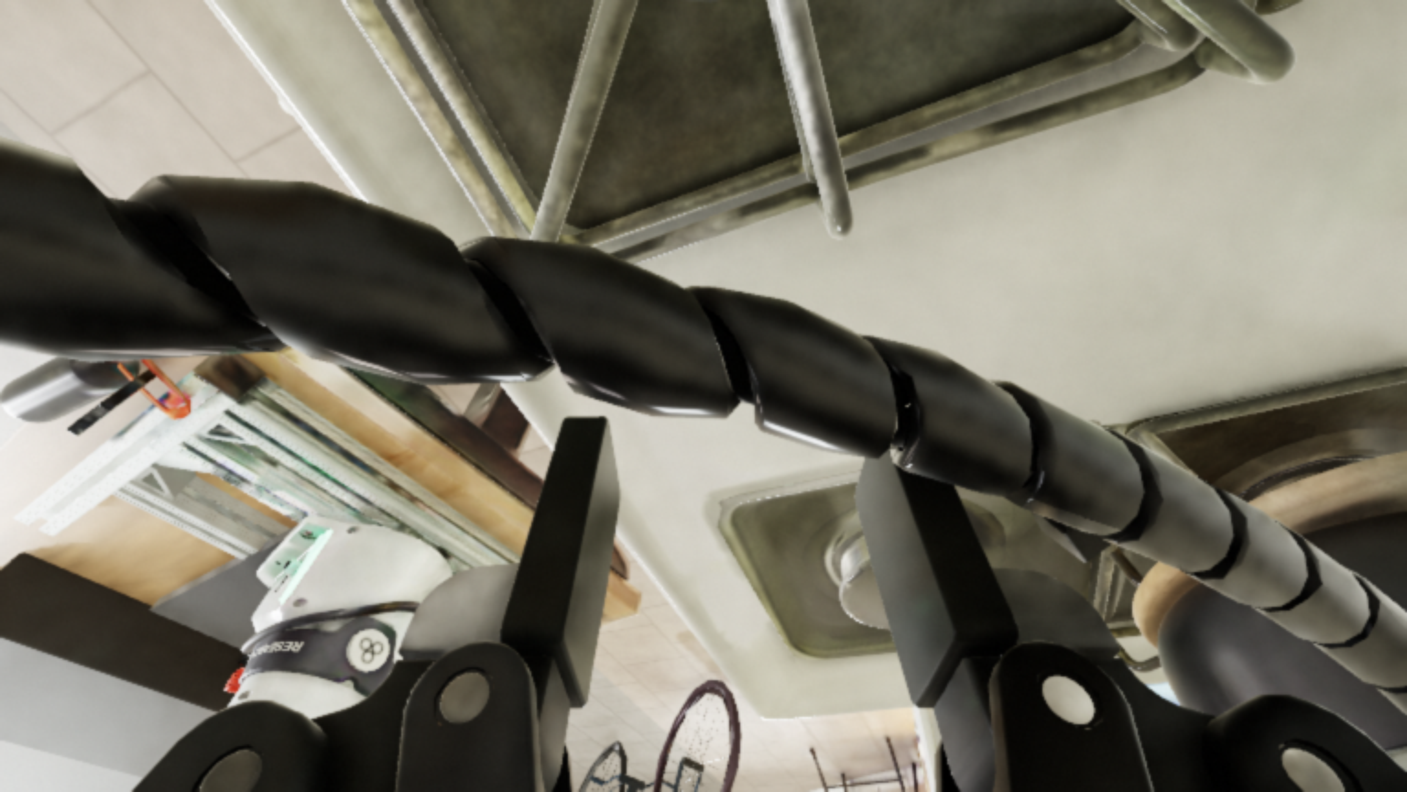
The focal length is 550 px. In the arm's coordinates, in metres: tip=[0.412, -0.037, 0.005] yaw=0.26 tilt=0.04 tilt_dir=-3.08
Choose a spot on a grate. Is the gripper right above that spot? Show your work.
Grate: pixel (1259, 44)
Where the gripper would land: (735, 217)
Error right in the picture ≈ 0.105 m
Error up in the picture ≈ 0.052 m
Picture right, in the arm's axes = (cos(yaw), sin(yaw)) = (cos(0.26), sin(0.26)) = (0.966, 0.257)
Picture up, in the arm's axes = (-sin(yaw), cos(yaw)) = (-0.257, 0.966)
Move = error right × picture right + error up × picture up = 0.105 × (0.966, 0.257) + 0.052 × (-0.257, 0.966) = (0.088, 0.077) m
New position = tip + move = (0.412, -0.037) + (0.088, 0.077) = (0.500, 0.040) m
Length of the move = √(0.088² + 0.077²) = 0.117 m
Lined up (within 0.02 m)? 0.117 ≥ 0.02, so no
